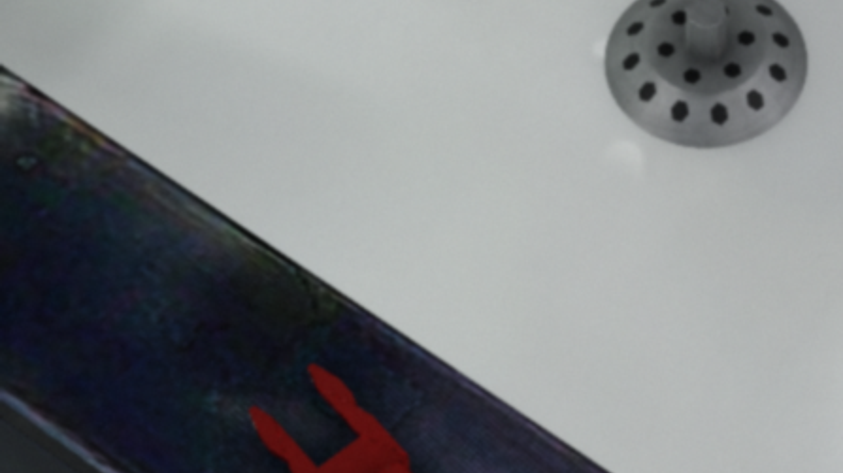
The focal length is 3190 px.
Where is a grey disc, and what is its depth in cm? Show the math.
Position in the image: (736, 76)
Edge pixels: (603, 63), (806, 63)
Size in the image = 806 - 603 = 203 px
Actual size ~ 7.5 cm
Depth = focal length * actual size / size in the image = 3190 * 7.5 / 203 = 117.9 cm
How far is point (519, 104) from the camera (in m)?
1.17
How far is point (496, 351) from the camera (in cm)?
111.6
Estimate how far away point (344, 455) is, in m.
0.92
